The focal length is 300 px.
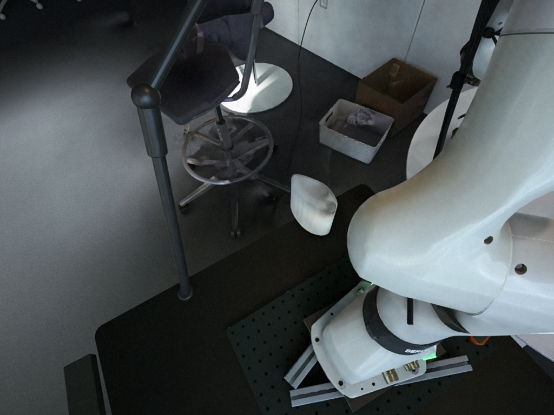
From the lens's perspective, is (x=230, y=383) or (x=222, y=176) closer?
(x=230, y=383)

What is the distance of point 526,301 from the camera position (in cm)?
25.1

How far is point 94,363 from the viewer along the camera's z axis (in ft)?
2.165

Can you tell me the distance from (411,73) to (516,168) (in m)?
2.095

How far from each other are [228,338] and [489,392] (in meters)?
0.508

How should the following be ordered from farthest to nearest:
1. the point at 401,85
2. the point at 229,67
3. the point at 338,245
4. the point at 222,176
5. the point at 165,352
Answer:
the point at 401,85 > the point at 222,176 > the point at 229,67 > the point at 338,245 > the point at 165,352

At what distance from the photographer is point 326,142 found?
6.415 ft

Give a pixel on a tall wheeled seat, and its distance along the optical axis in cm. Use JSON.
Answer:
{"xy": [209, 81], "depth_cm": 130.1}

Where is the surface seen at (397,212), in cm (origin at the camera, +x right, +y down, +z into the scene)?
(11.0, 0.4, 27.2)

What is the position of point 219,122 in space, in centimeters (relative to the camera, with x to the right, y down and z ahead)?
(-26.9, -40.2, 141.1)

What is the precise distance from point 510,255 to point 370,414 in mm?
443

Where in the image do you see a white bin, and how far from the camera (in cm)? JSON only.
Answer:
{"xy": [349, 134], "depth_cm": 202.7}

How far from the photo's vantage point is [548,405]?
53.7 cm

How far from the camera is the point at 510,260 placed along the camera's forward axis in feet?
0.818

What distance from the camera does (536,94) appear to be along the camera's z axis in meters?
0.199

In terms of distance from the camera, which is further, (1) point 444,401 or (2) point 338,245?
(2) point 338,245

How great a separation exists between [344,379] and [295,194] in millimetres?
380

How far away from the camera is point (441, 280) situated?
0.263m

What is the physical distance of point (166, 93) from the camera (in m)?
1.272

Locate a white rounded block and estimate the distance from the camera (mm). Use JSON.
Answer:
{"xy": [309, 213], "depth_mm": 680}

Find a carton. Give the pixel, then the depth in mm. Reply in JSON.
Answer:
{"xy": [395, 89], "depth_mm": 2153}
